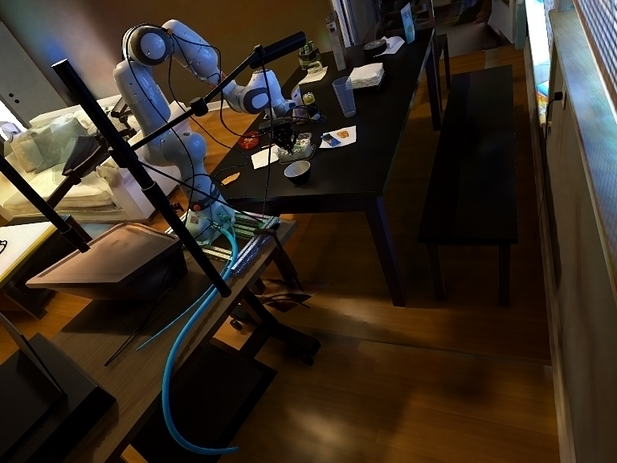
1. How far off is the point at (108, 232) from whoever took this picture? Tell me briefly.
Roughly 1.46 metres from the viewpoint.
2. Which is at a greater distance from the camera, the point at (495, 79) or the bench @ (471, 149)? Answer in a sentence.
My answer is the point at (495, 79).
3. At what distance from the camera does the point at (362, 170) appear? Tell me briefly.
Close to 1.52 metres.
4. Of the point at (280, 112) and the point at (218, 323), which is a longer way from the camera? Answer in a sentence.
The point at (280, 112) is deeper.
